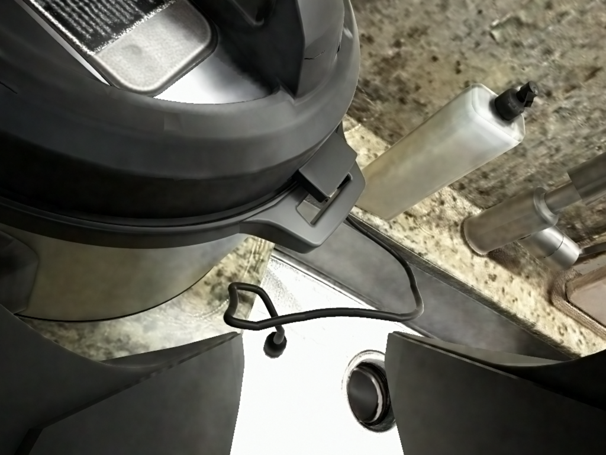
camera range to the white soap bottle @ x=479, y=123 (cm) ... 39.1
the faucet @ x=515, y=217 depth value (cm) ... 54.5
the point at x=29, y=287 distance to camera (cm) ... 23.1
distance the faucet @ x=515, y=217 to the point at x=228, y=224 (cm) ... 44.2
the white soap bottle @ x=479, y=123 to the point at x=202, y=225 straight line (cm) ... 28.4
viewer distance to the point at x=157, y=127 (cm) ... 15.4
farther from camera (the point at x=584, y=346 vs the point at x=38, y=163) ... point at x=584, y=346
